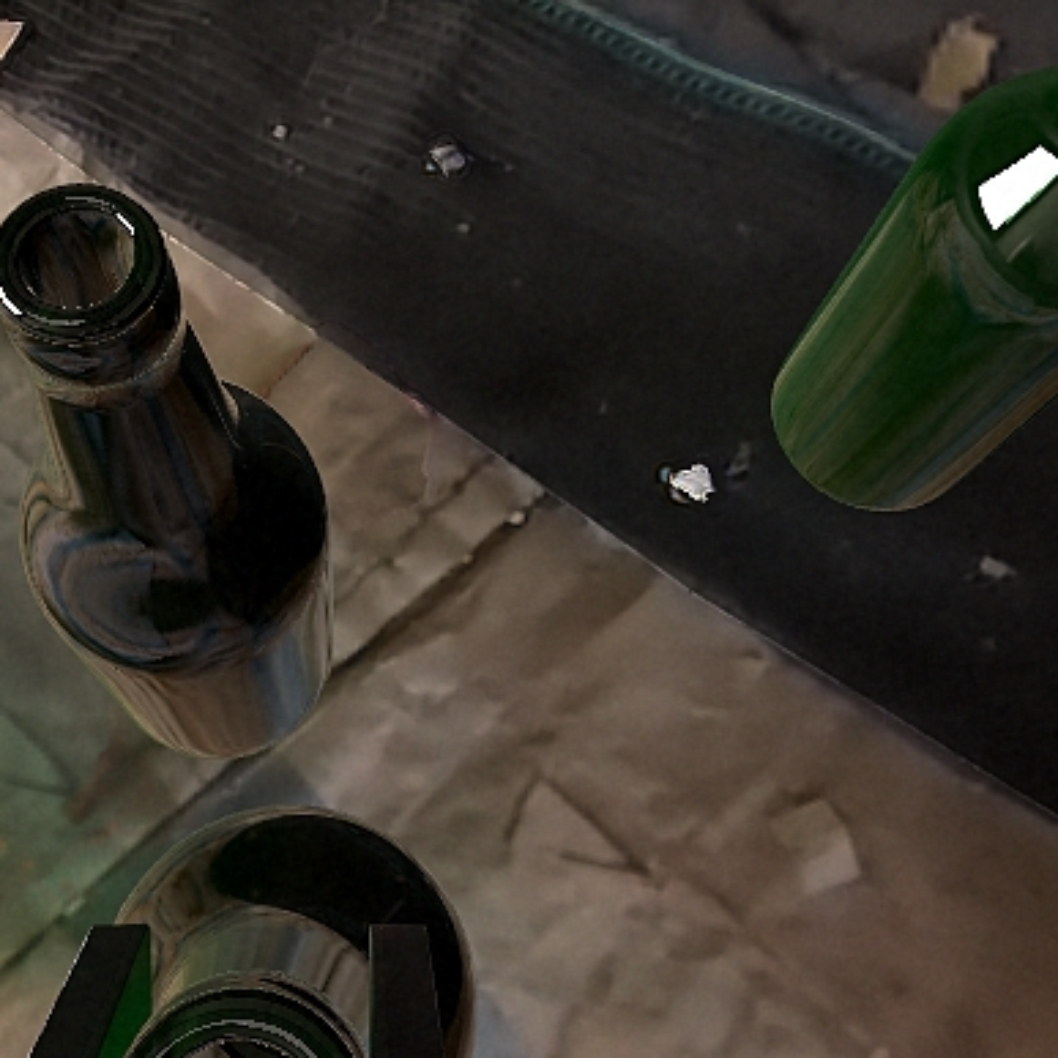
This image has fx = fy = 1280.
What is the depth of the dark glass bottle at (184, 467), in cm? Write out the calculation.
True span ≈ 6.3 cm
Edge pixels: (25, 486), (311, 452)
Span in pixels = sqrt((311 - 25)^2 + (486 - 452)^2) = 288 px
Depth = focal length * true span / span in pixels = 1280 * 6.3 / 288 = 28.0 cm
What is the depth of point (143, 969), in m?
0.148
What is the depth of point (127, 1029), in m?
0.138
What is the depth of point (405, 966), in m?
0.140
